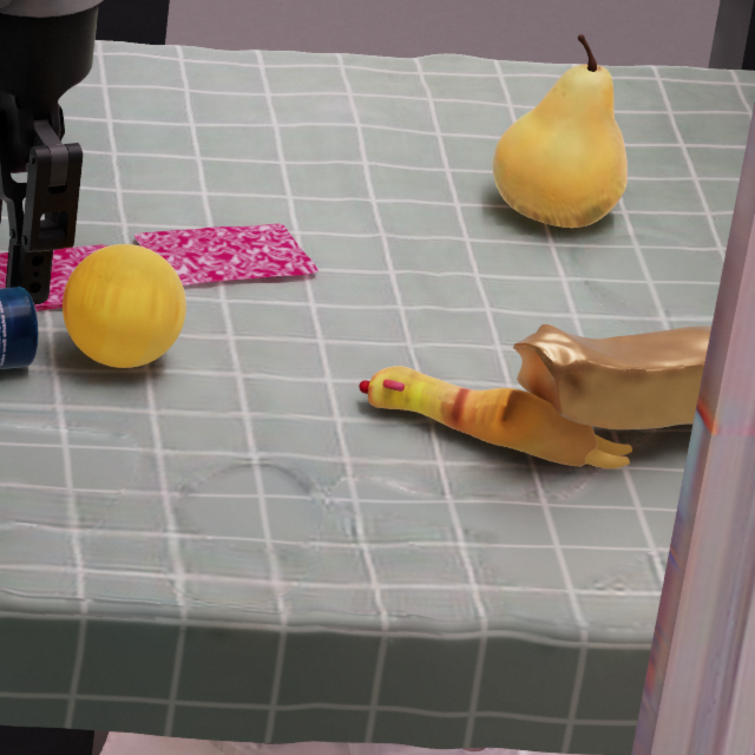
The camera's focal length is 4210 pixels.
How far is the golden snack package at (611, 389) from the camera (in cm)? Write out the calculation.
Real size ≈ 4.9 cm
Opposite edges: (611, 429), (612, 337)
Size in the image = √((612 - 611)² + (429 - 337)²) = 92 px
Distance from the camera = focal length × real size / size in the image = 4210 × 4.9 / 92 = 224.2 cm
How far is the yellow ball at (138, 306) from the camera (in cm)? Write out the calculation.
Real size ≈ 6.3 cm
Opposite edges: (62, 306), (186, 306)
Size in the image = 186 - 62 = 124 px
Distance from the camera = focal length × real size / size in the image = 4210 × 6.3 / 124 = 213.9 cm
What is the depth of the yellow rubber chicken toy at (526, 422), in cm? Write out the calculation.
Real size ≈ 13.4 cm
Opposite edges: (372, 377), (627, 452)
Size in the image = √((627 - 372)² + (452 - 377)²) = 266 px
Distance from the camera = focal length × real size / size in the image = 4210 × 13.4 / 266 = 212.1 cm
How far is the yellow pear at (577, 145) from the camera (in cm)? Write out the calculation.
Real size ≈ 8.0 cm
Opposite edges: (524, 215), (613, 99)
Size in the image = √((613 - 524)² + (215 - 99)²) = 146 px
Distance from the camera = focal length × real size / size in the image = 4210 × 8.0 / 146 = 230.7 cm
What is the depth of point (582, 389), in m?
2.076
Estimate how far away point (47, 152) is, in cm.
210.1
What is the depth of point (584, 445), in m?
2.106
